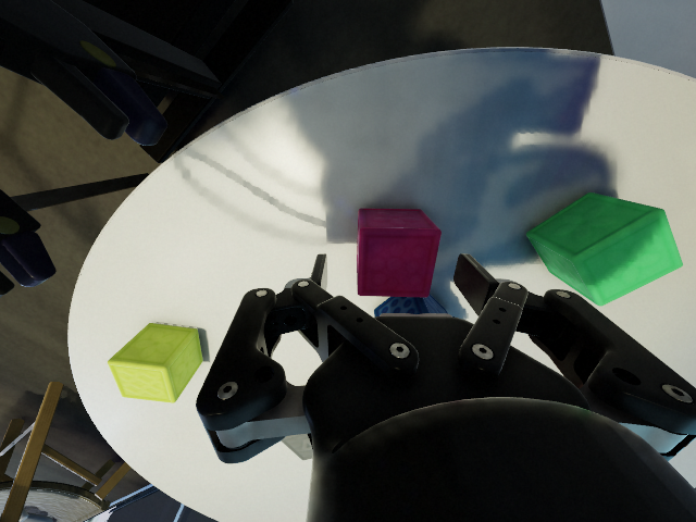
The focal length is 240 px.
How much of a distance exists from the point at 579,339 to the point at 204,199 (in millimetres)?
253

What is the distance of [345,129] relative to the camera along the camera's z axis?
7.07 inches

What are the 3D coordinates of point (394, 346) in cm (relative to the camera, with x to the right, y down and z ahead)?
(1.4, 2.7, 7.6)

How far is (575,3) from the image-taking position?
0.663 metres

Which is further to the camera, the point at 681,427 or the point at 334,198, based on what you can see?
the point at 334,198

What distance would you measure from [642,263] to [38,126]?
59.00 inches

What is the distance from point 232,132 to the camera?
0.596 feet

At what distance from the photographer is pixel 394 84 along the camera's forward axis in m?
0.166

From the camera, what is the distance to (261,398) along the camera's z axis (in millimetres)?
67

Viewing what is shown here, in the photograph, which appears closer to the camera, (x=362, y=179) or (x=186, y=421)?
(x=362, y=179)

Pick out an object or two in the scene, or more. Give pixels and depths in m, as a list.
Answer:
- magenta cube (388, 272): 0.172 m
- yellow-green cube (156, 363): 0.227 m
- green cube (592, 243): 0.165 m

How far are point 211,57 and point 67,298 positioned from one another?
132.5cm

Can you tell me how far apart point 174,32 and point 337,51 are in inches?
16.34

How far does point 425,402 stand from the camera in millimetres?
67

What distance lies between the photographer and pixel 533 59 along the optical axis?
159 mm

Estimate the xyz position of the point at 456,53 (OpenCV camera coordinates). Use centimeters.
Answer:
(7.1, -13.6, 15.8)

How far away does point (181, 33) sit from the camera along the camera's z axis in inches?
22.29

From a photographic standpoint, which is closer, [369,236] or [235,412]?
[235,412]
